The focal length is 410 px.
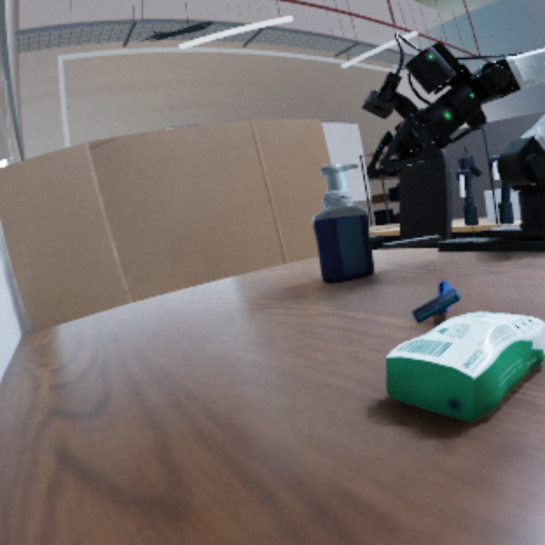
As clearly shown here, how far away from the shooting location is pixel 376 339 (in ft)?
0.968

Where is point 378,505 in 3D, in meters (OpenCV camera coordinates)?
(0.035, 0.077, 0.117)

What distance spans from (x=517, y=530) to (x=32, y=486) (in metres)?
0.209

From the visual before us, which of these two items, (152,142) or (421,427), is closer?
(421,427)

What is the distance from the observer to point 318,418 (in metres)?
0.190

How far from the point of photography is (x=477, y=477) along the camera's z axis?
4.63 inches

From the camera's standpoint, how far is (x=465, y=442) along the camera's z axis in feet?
0.462

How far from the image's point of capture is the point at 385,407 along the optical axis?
0.187m

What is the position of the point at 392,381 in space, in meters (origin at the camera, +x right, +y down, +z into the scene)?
(0.059, 0.053, 0.191)

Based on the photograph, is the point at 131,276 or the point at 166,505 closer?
the point at 166,505

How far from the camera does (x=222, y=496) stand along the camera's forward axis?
0.455 feet

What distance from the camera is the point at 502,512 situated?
97 millimetres

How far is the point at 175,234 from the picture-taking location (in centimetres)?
85.4

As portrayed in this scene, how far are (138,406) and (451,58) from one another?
623 millimetres

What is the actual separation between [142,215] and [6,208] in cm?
28.2

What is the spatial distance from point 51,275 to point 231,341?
51.7 cm

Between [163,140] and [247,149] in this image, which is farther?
[247,149]

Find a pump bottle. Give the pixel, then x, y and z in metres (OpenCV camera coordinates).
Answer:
(346,233), at (0.103, -0.056, 0.564)
